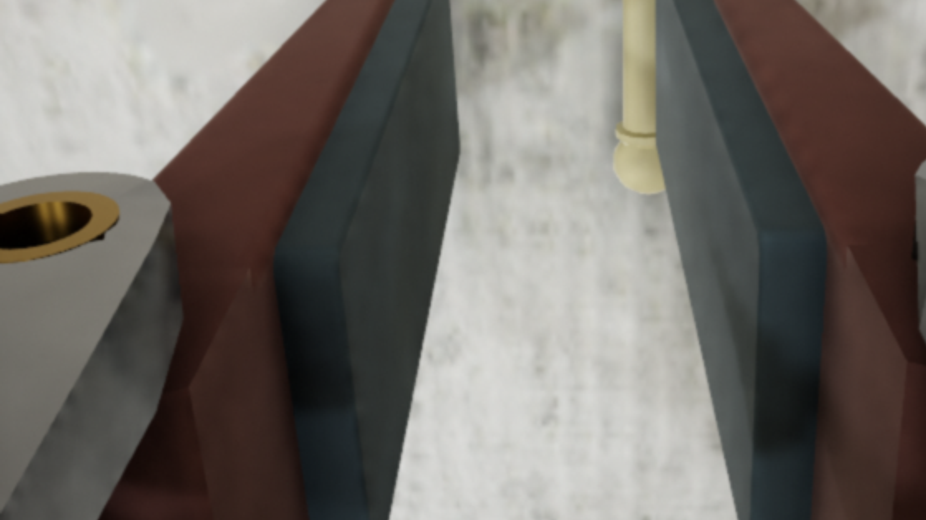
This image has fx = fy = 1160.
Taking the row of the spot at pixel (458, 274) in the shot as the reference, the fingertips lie above it.
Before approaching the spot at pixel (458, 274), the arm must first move 1 cm to the left and 3 cm down.
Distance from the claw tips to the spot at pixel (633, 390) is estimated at 5 cm.
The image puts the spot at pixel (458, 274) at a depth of 13 cm.
